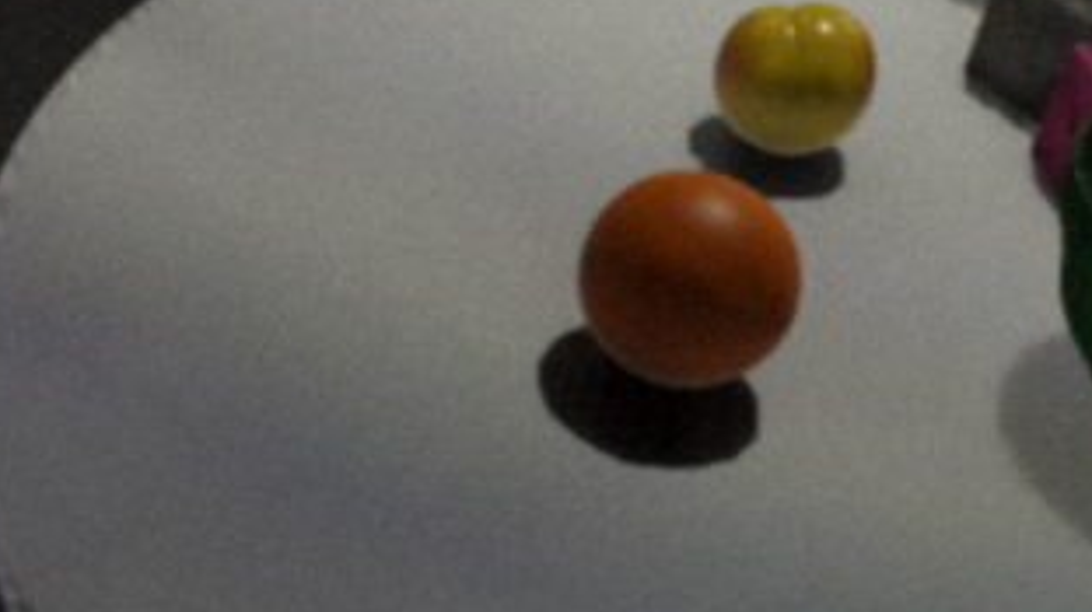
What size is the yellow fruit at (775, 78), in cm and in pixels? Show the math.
Physical size ≈ 6.1 cm
Edges: (714, 78), (875, 78)
Apparent size = 875 - 714 = 161 px
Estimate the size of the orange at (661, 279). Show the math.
Physical size ≈ 7.1 cm
Edges: (577, 279), (800, 279)
Apparent size = 800 - 577 = 223 px
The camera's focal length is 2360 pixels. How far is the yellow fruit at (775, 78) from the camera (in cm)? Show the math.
Distance from the camera = focal length * physical size / apparent size = 2360 * 6.1 / 161 = 89.4 cm
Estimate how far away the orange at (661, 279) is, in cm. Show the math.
Distance from the camera = focal length * physical size / apparent size = 2360 * 7.1 / 223 = 75.1 cm
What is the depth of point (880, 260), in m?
0.879
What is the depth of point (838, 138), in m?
0.914
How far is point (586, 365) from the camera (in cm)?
78.7
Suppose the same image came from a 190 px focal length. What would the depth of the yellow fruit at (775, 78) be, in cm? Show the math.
Distance from the camera = focal length * physical size / apparent size = 190 * 6.1 / 161 = 7.2 cm
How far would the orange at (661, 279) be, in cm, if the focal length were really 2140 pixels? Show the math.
Distance from the camera = focal length * physical size / apparent size = 2140 * 7.1 / 223 = 68.1 cm
